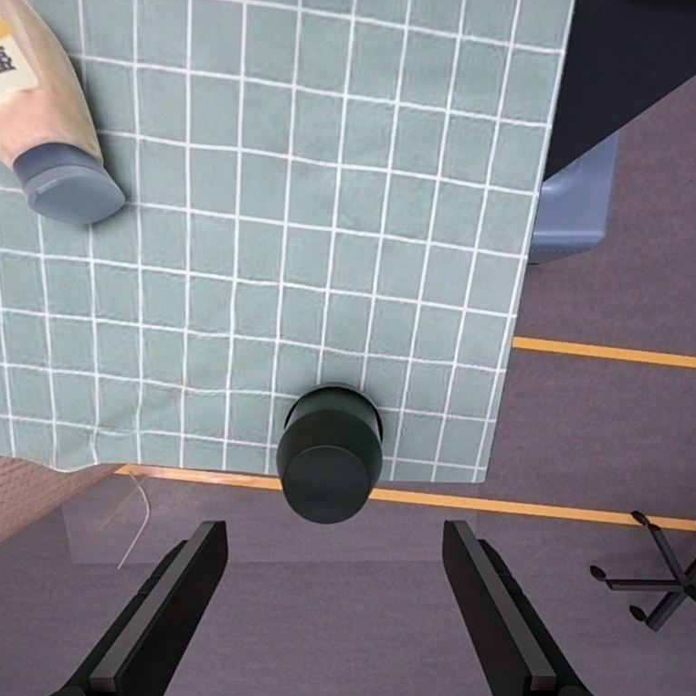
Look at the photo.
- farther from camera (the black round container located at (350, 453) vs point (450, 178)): point (450, 178)
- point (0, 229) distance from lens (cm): 16.9
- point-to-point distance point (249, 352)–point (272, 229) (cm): 10.3
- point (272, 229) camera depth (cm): 16.9
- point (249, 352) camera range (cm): 18.2
